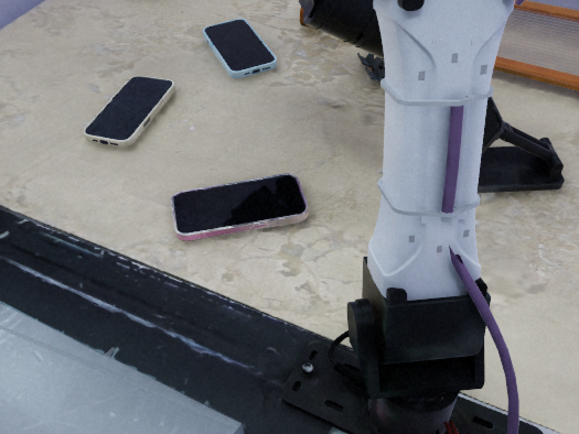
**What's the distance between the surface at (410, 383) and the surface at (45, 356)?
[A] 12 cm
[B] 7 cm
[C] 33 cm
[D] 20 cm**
[C]

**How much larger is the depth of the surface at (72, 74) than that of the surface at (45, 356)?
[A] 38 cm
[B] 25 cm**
[A]

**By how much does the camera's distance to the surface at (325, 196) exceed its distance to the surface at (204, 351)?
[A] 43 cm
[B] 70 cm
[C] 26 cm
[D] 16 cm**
[D]

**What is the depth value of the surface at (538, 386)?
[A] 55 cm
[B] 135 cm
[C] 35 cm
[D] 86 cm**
[A]

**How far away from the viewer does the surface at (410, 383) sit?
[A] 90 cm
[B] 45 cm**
[B]

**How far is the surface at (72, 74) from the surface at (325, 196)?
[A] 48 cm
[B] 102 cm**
[A]

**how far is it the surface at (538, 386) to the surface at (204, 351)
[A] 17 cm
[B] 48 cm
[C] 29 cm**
[C]

